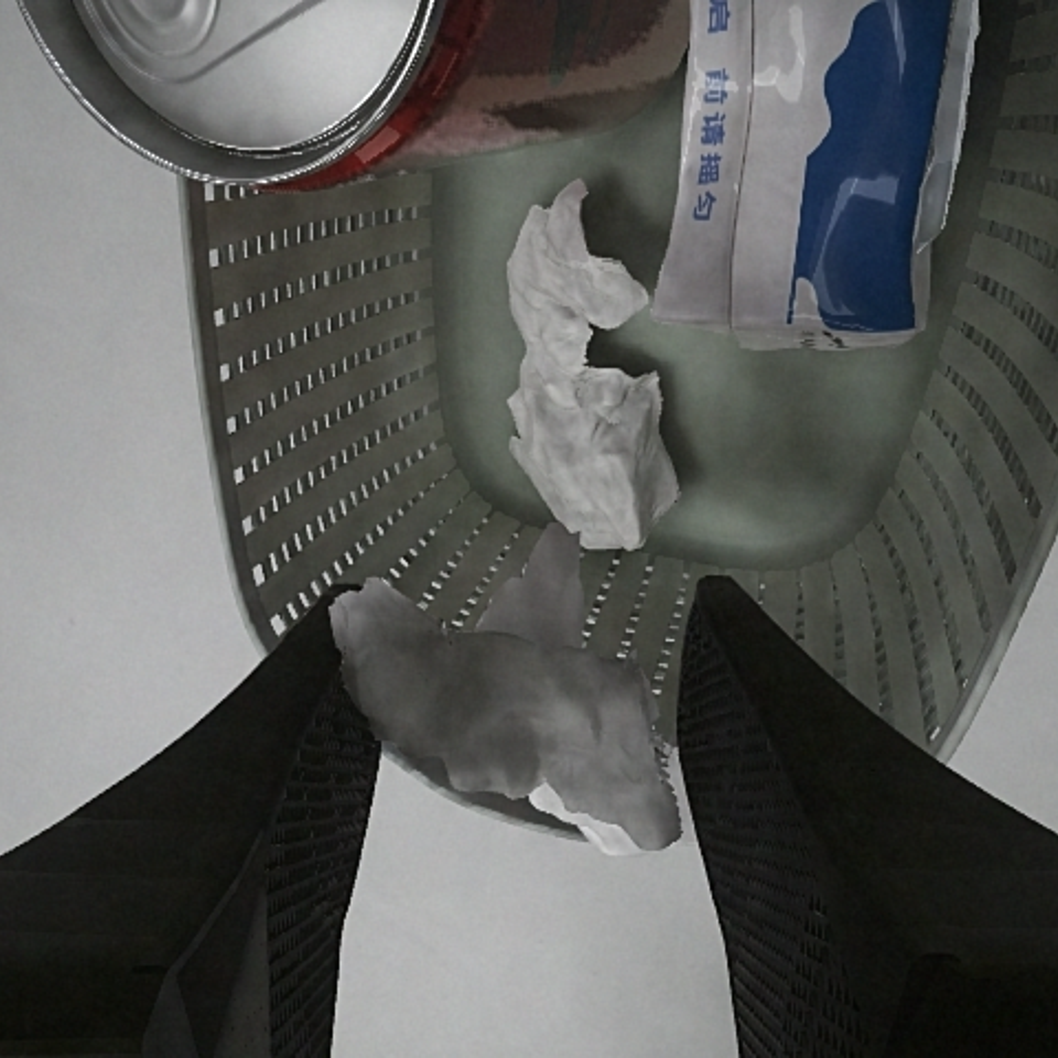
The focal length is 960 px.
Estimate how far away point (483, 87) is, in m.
0.113
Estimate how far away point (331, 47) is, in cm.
10.2
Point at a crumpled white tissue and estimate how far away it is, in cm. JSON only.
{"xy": [605, 488], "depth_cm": 24.2}
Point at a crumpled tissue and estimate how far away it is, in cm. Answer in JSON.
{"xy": [426, 686], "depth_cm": 10.7}
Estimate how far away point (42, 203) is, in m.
0.295
